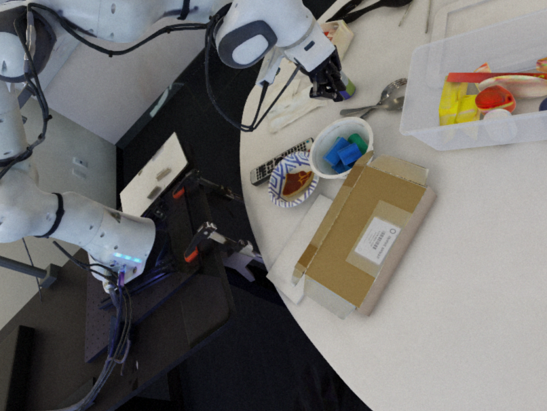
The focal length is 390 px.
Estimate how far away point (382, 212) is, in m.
0.73
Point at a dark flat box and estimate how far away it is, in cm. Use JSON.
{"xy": [5, 375], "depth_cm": 123.7}
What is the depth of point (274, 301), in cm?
127.2
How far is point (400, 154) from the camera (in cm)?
82.3
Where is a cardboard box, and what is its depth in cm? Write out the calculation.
Position in the image: (356, 255)
Edge pixels: (323, 307), (405, 161)
Apparent span = √((405 - 323)² + (307 - 161)²) = 167 px
Physical span ≈ 31.6 cm
Depth = focal length × physical span / apparent span = 390 × 31.6 / 167 = 73.8 cm
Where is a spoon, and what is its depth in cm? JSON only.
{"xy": [400, 100], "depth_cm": 87.8}
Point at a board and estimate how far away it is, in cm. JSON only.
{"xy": [144, 181], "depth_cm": 122.0}
